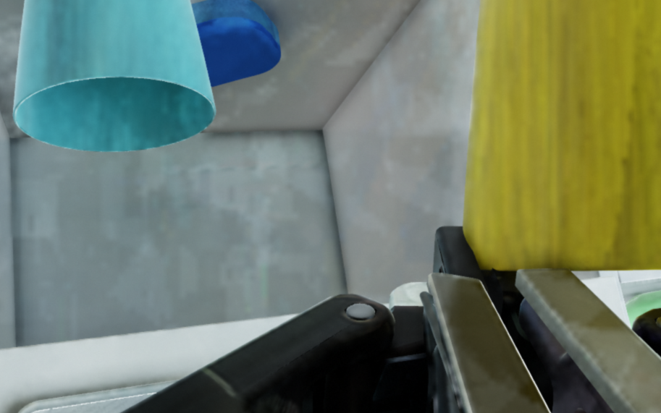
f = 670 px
From where the picture was taken, the turquoise cup at (76, 64) is about 23.7 cm away.
Point (410, 332) appears at a camera distance of 12.2 cm.
The distance from the turquoise cup at (76, 64) to point (127, 268) is 26.9 cm.
Point (578, 115) appears at a camera distance of 12.7 cm.
In camera coordinates, point (607, 372) has a depth of 8.8 cm.
From the lens, point (358, 253) is about 49.8 cm away.
The estimated depth of point (127, 268) from the camera is 48.3 cm.
From the lens, point (27, 177) is about 47.9 cm away.
